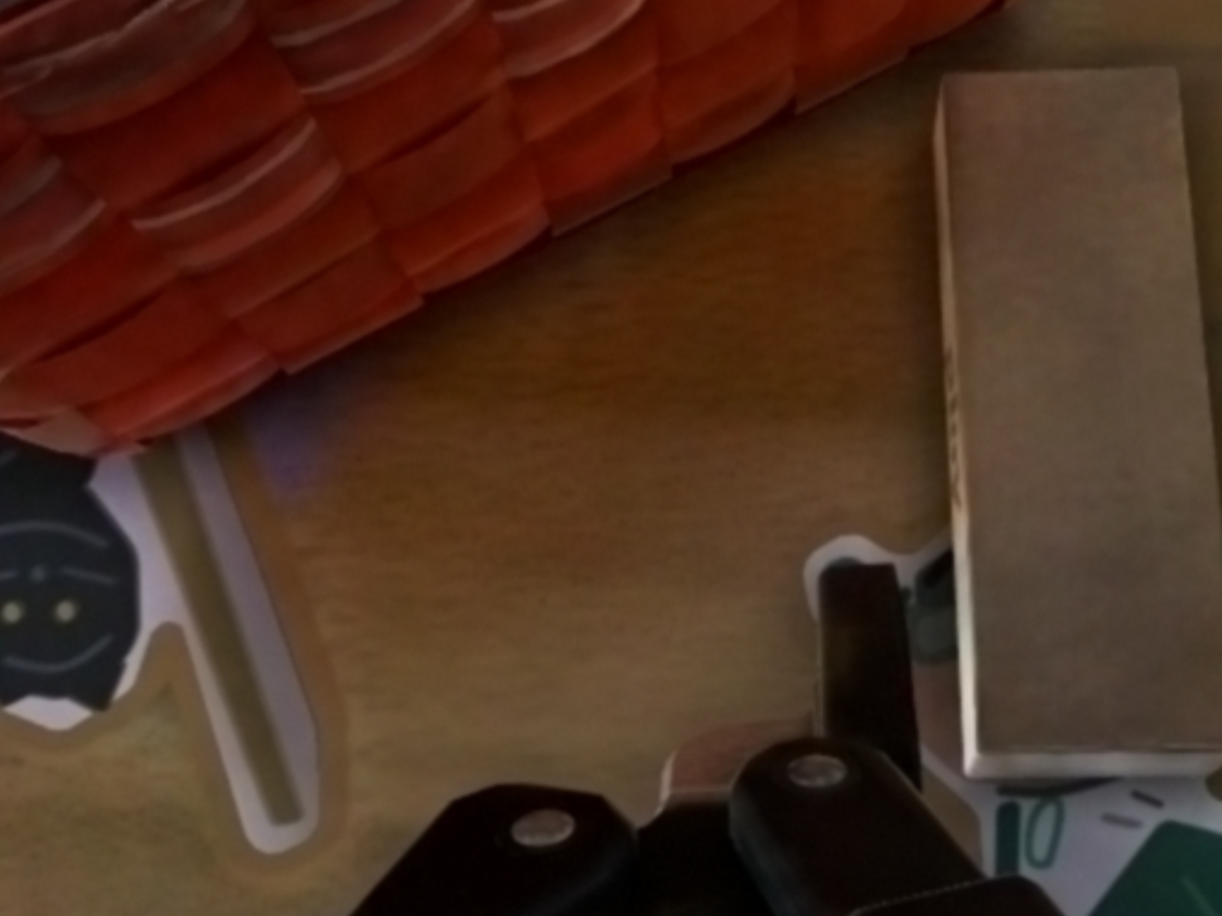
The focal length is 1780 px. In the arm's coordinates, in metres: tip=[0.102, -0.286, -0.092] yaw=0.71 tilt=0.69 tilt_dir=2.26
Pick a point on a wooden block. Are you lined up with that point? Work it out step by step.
Wooden block: pixel (1036, 242)
Going straight down, the gripper lands at: (1129, 651)
Gap right in the picture: about -0.006 m
Gap up in the picture: about 0.044 m
Picture right, in the arm's axes = (cos(yaw), sin(yaw)) = (cos(0.71), sin(0.71)) = (0.758, 0.652)
Picture up, in the arm's axes = (-sin(yaw), cos(yaw)) = (-0.652, 0.758)
Move = gap right * picture right + gap up * picture up = -0.006 * (0.758, 0.652) + 0.044 * (-0.652, 0.758) = (-0.033, 0.029) m
New position = tip + move = (0.102, -0.286) + (-0.033, 0.029) = (0.069, -0.257) m
Length of the move = sqrt((-0.033)^2 + 0.029^2) = 0.044 m
Lined up (within 0.02 m)? 0.044 >= 0.02, so no
